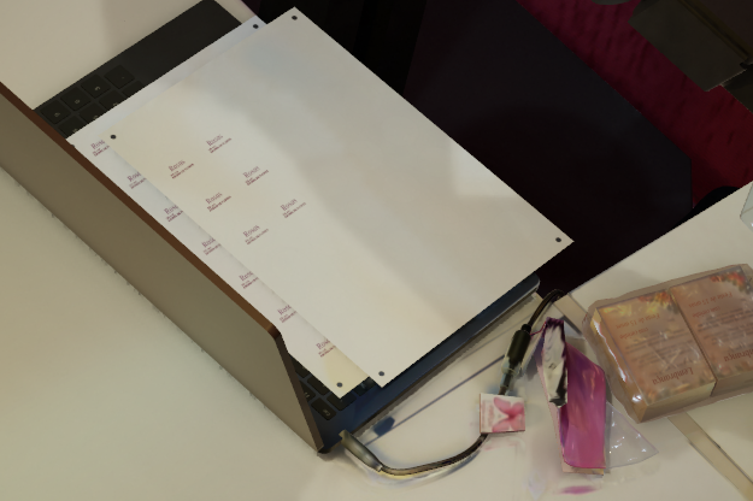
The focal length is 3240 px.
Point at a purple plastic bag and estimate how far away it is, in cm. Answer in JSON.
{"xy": [581, 420], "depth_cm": 231.4}
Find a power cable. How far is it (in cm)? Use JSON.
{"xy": [362, 452], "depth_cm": 227.6}
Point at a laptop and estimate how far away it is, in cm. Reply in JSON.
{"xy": [196, 298], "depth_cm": 216.5}
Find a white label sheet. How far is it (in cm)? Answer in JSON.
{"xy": [431, 230], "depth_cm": 240.6}
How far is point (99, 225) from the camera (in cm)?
224.6
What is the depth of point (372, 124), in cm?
246.1
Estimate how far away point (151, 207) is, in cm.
238.0
